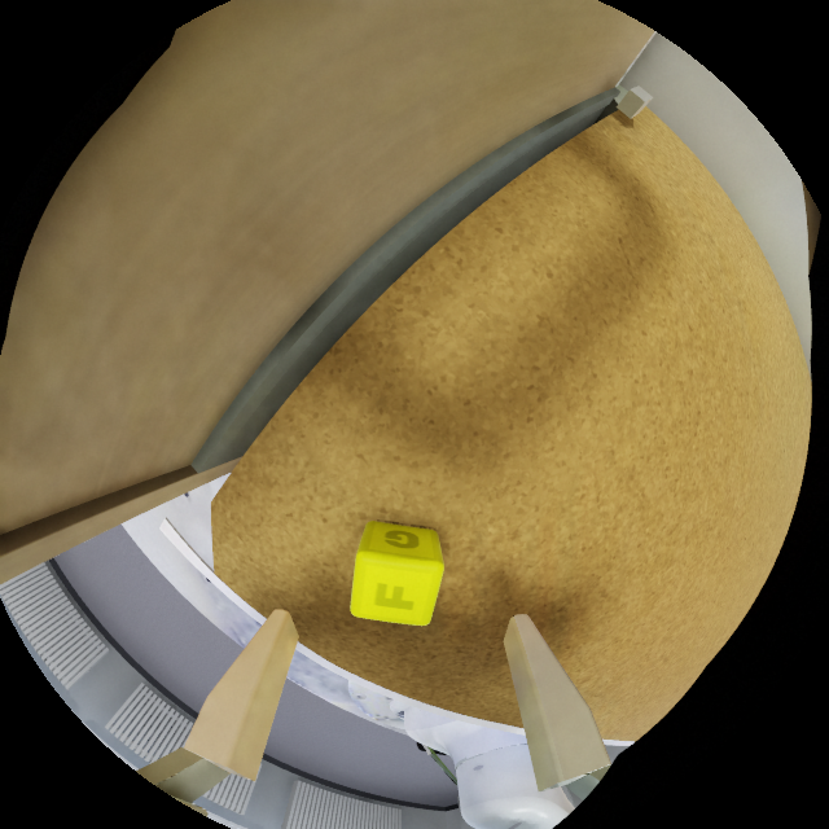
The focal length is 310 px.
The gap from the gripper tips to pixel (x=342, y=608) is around 7 cm.
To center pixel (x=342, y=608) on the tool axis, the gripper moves 3 cm left and 4 cm down.
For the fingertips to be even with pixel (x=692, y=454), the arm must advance 6 cm.
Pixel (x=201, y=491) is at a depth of 34 cm.
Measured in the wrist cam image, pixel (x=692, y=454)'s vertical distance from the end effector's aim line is 4 cm up.
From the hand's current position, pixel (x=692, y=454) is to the right.
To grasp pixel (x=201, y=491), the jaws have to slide left.
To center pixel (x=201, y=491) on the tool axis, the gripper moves 28 cm left and 8 cm down.
